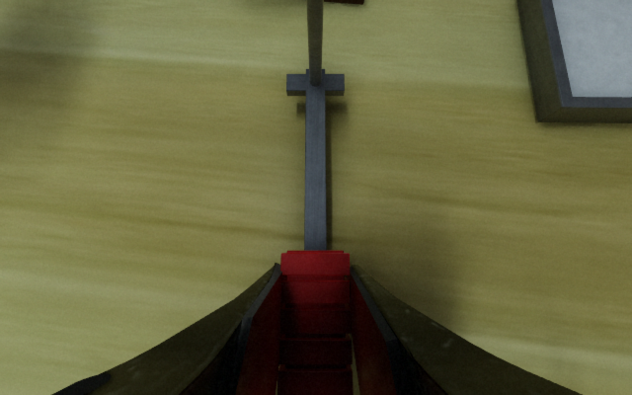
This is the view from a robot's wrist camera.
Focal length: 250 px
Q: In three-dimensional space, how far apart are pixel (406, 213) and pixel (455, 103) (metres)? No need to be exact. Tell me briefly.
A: The straight-line distance between pixel (406, 213) and pixel (455, 103) is 0.07m.
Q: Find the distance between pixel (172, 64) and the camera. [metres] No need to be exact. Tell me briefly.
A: Looking through the camera, pixel (172, 64) is about 0.16m away.
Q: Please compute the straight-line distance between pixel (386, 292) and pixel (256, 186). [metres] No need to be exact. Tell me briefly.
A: The real-world distance between pixel (386, 292) and pixel (256, 186) is approximately 0.09m.
